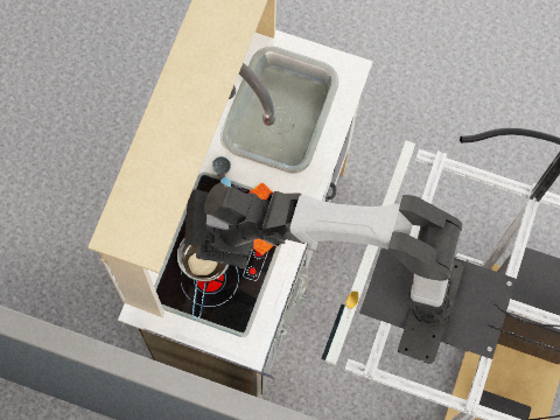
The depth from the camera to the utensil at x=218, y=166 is 7.2 feet.
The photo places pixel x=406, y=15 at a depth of 9.9 feet.
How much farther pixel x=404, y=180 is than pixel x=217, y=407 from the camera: 3.5 feet.
